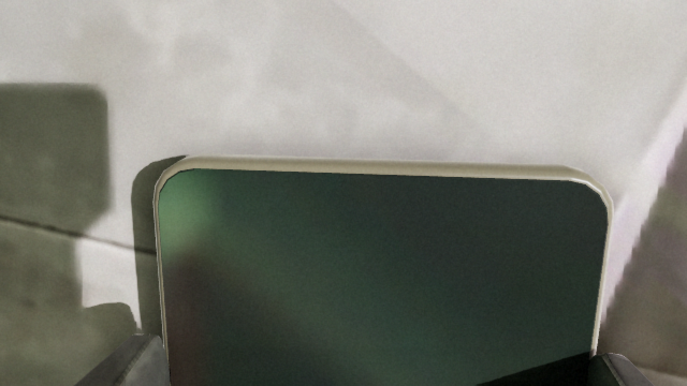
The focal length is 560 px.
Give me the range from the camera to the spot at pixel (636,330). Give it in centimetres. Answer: 12.1
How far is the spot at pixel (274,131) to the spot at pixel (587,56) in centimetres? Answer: 6.1
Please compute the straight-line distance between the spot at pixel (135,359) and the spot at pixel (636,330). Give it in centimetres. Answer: 10.0
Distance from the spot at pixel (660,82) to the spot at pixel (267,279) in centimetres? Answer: 8.2
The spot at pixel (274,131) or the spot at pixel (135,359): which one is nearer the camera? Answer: spot at pixel (135,359)
